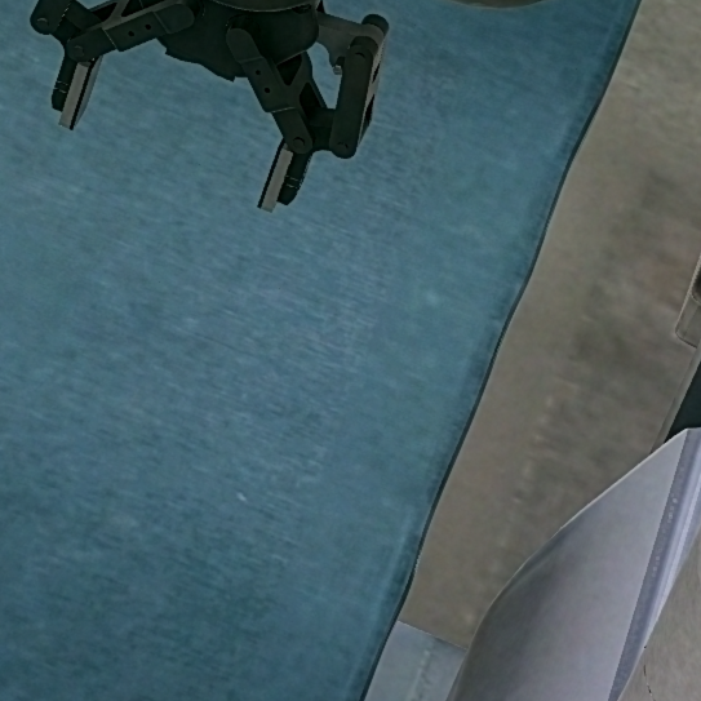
Comparing the spot at pixel 656,222 and the spot at pixel 289,586, the smaller distance from the camera belongs to the spot at pixel 289,586.
The picture puts the spot at pixel 325,514 at a depth of 259cm.
In camera coordinates, the spot at pixel 507,227 has a depth of 279cm.
